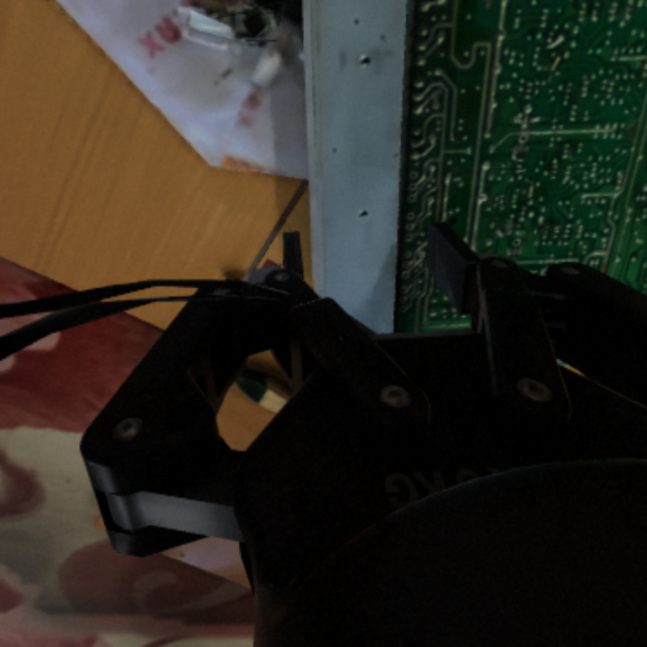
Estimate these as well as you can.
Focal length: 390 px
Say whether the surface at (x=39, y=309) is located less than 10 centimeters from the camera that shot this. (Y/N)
Y
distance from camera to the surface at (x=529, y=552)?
about 4.1 centimeters
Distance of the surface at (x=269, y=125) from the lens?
about 22.3 centimeters
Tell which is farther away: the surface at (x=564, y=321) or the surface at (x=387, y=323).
the surface at (x=387, y=323)
